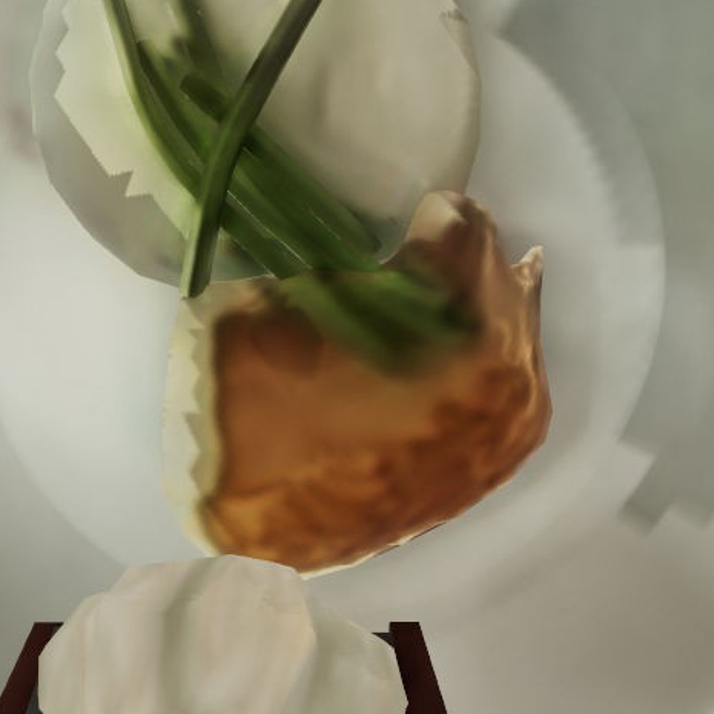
Compute the depth of the green beans at x=314, y=235 in camera coordinates. (in cm) Answer in a sentence.
The estimated depth of the green beans at x=314, y=235 from the camera is 20.2 centimetres.
What's the camera's distance to the cutlet at x=337, y=473? (in cm) Answer in a sentence.
The depth of the cutlet at x=337, y=473 is 20.0 centimetres.
What's the camera depth reading for pixel x=300, y=60? (in cm) Answer in a sentence.
Pixel x=300, y=60 appears at a camera distance of 21.3 centimetres.
